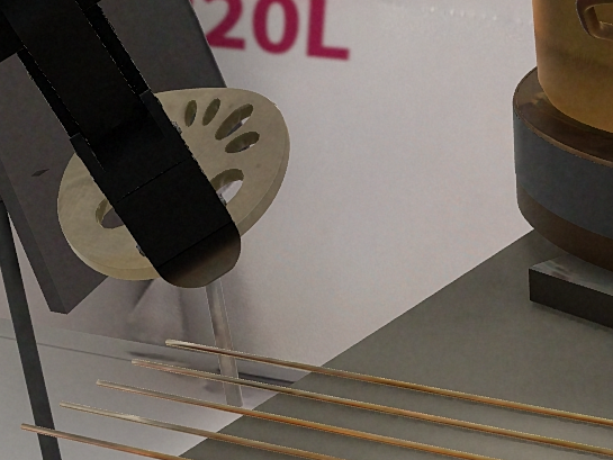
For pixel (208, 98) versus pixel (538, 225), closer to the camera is pixel (208, 98).
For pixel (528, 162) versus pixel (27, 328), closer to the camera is pixel (528, 162).
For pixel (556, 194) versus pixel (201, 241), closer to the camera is pixel (201, 241).
